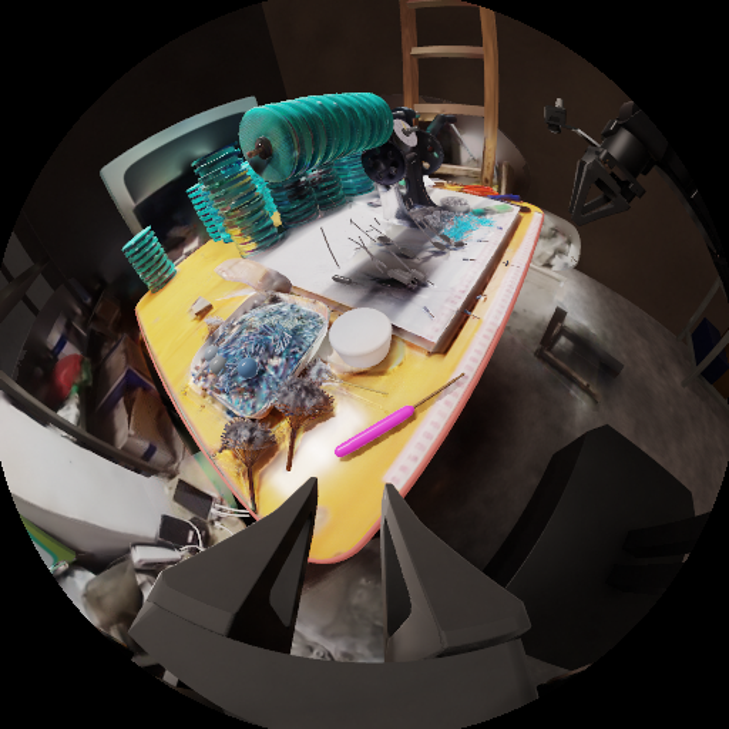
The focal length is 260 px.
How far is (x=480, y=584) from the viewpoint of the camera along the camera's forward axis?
1.45 inches

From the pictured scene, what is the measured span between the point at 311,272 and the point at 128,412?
103.3 centimetres

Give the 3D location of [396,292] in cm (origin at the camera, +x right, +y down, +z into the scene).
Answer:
(3.2, -7.2, 25.3)

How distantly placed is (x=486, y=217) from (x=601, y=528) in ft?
2.366

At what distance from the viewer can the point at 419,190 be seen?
341 millimetres

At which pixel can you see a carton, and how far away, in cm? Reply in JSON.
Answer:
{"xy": [117, 373], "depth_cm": 73.7}

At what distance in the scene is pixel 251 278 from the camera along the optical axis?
0.277 meters

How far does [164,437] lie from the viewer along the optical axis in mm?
886

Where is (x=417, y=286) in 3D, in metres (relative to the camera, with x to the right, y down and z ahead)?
(0.054, -0.079, 0.253)

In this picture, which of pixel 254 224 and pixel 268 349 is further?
pixel 254 224

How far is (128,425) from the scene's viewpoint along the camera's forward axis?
2.293 ft

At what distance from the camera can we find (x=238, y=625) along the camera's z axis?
2.4cm

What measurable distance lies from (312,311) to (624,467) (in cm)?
81.5

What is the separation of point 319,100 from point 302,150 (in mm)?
66

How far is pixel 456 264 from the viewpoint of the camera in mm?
268

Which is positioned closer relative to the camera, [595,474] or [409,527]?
[409,527]

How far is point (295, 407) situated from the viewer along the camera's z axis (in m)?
0.188

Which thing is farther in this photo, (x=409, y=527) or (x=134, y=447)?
(x=134, y=447)
